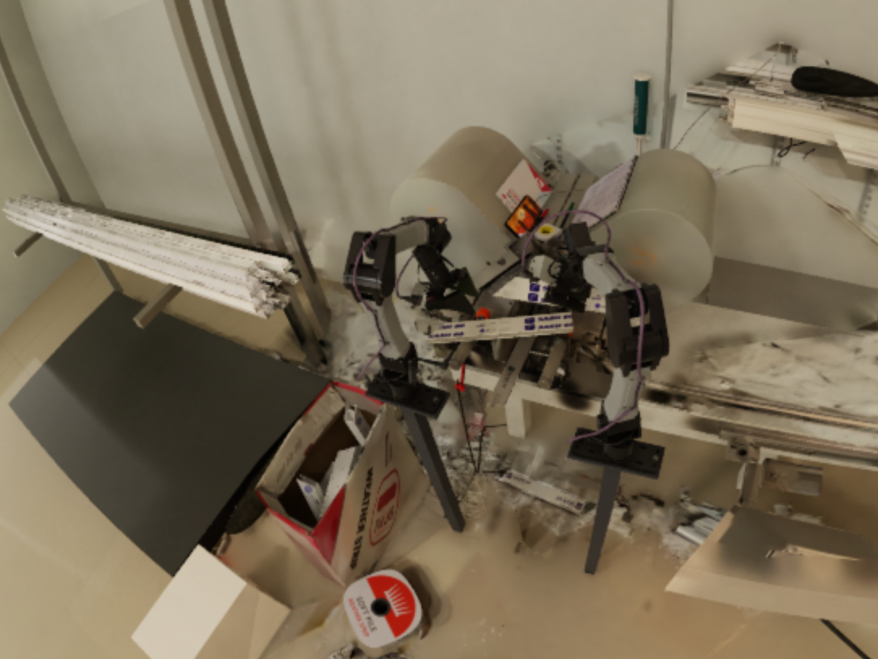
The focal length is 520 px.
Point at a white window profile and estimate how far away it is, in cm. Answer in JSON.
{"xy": [515, 327], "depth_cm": 133.6}
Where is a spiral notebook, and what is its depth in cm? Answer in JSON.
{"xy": [608, 199], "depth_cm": 134.5}
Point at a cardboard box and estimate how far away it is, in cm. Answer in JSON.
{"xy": [213, 614], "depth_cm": 128.9}
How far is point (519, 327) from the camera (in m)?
1.334
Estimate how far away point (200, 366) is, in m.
2.517
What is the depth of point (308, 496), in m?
1.686
